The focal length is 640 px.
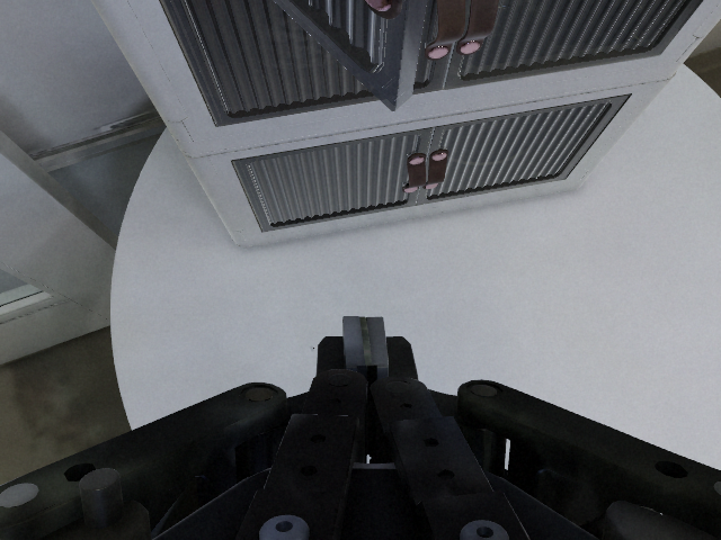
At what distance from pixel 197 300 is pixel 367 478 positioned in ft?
2.448

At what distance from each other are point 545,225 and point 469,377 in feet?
0.754

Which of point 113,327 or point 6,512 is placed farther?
point 113,327

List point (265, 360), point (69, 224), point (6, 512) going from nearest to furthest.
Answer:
point (6, 512) < point (265, 360) < point (69, 224)

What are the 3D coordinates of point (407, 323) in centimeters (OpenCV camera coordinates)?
(6.0, 6.8, 81.4)

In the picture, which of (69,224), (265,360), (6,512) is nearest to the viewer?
(6,512)

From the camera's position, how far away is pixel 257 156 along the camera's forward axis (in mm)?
599

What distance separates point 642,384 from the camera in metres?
0.795

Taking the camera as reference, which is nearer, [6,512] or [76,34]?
[6,512]

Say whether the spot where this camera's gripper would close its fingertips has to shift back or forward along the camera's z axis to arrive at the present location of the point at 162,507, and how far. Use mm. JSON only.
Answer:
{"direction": "back", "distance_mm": 72}

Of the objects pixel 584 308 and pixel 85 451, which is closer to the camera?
pixel 85 451

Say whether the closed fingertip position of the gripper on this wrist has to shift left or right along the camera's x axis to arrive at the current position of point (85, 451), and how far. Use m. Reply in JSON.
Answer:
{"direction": "left", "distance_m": 0.049}

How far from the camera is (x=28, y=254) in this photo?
3.430 ft

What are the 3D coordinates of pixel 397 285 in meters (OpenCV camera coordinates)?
(0.047, 0.020, 0.827)

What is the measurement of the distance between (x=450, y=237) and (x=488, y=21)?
0.424 meters

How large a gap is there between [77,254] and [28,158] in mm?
275

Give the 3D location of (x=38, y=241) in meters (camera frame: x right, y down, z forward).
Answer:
(-0.512, -0.046, 1.016)

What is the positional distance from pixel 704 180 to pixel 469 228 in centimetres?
33.2

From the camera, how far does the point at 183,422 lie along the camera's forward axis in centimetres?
11.9

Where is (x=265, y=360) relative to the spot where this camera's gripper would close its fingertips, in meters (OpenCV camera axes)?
(-0.121, 0.092, 0.617)

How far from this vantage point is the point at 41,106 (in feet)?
3.062

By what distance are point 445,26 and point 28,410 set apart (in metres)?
1.422

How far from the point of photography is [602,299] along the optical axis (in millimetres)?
823

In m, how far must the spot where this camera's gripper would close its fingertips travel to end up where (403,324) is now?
0.634

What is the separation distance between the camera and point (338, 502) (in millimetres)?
88

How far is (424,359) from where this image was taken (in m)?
0.801

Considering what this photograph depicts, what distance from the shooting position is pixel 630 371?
799 mm
